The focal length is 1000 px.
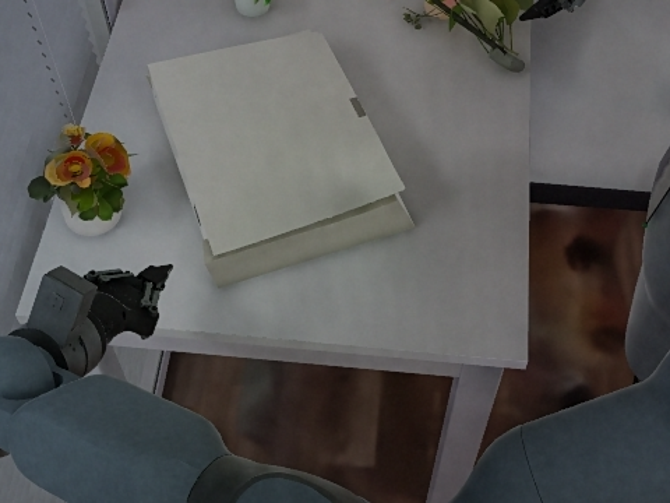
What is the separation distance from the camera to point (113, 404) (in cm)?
82.3

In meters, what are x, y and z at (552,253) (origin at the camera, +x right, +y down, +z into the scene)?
(0.469, 0.005, 2.158)

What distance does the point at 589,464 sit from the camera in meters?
0.64

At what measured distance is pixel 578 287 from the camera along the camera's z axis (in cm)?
211.0

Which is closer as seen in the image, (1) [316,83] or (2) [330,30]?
(1) [316,83]

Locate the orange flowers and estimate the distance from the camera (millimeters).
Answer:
(92, 178), 1172 millimeters

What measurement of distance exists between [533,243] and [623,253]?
19.3 centimetres

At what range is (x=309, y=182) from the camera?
3.980 ft

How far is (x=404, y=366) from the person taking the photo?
1220mm

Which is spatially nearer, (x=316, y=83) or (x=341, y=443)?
(x=316, y=83)

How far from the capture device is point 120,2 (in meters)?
1.55

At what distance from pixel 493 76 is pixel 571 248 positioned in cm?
84.1

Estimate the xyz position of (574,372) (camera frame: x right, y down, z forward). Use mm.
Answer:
(480, 242, 2000)

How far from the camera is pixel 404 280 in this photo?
1225 millimetres

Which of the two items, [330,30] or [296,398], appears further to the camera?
[296,398]

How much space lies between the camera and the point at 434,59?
1.43 meters

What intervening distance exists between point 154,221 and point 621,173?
47.48 inches

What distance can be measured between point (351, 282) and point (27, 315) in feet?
1.27
